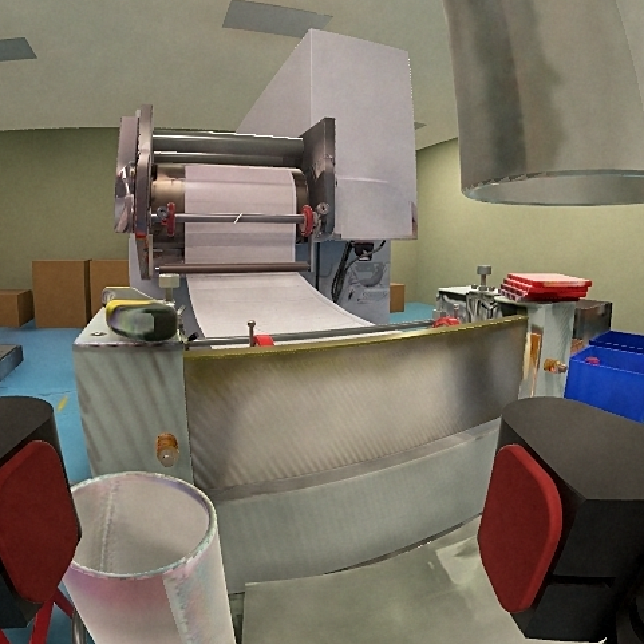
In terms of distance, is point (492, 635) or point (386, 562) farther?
point (386, 562)

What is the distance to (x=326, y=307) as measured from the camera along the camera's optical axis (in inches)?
31.58

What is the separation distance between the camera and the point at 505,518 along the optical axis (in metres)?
0.071

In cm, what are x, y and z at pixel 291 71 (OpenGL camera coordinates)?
(-9.8, 85.7, -114.7)

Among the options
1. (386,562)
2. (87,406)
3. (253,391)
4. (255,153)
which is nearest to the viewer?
(87,406)

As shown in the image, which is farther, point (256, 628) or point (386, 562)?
point (386, 562)

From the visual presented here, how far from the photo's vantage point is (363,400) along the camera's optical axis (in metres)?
0.326

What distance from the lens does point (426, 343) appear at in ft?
1.124

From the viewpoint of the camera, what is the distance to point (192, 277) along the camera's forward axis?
35.21 inches

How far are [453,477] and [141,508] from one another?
0.296 m

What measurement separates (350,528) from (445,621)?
124mm

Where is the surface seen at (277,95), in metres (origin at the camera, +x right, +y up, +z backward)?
(-0.162, 0.855, -1.301)

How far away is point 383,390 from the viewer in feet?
1.091

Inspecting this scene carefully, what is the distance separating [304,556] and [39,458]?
314mm

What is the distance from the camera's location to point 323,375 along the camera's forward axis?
1.003 feet

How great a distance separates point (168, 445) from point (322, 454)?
13.7 cm

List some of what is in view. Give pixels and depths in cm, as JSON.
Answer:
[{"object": "red block", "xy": [514, 289], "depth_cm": 41.2}]

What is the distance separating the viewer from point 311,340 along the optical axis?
0.549 meters
